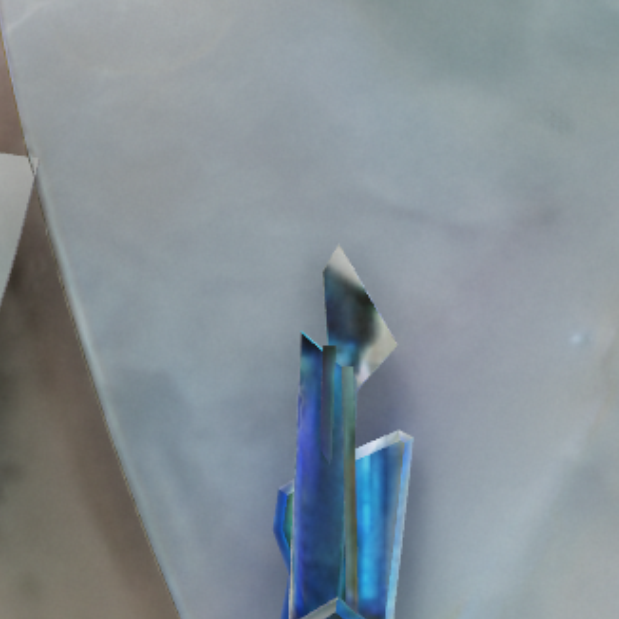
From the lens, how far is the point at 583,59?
0.581 feet

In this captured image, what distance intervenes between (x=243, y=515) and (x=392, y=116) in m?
0.111

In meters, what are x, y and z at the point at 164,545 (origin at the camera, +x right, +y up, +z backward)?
(-0.036, -0.057, -0.152)

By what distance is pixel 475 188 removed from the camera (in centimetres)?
16.9

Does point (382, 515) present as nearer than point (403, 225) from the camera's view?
Yes

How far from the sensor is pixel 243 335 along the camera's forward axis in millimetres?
162

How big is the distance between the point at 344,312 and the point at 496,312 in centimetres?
3.9

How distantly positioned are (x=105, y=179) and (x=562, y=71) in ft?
0.433

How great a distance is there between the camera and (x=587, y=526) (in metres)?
0.149

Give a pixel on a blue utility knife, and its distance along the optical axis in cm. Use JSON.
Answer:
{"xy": [314, 519], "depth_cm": 14.0}

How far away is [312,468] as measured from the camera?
0.143 m

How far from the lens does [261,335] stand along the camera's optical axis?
0.162 meters

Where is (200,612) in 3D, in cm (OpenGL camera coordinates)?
(-2.8, -7.4, -14.8)

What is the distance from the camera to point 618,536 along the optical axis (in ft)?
0.487

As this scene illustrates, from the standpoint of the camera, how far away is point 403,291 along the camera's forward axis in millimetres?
163

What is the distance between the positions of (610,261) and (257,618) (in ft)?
0.426
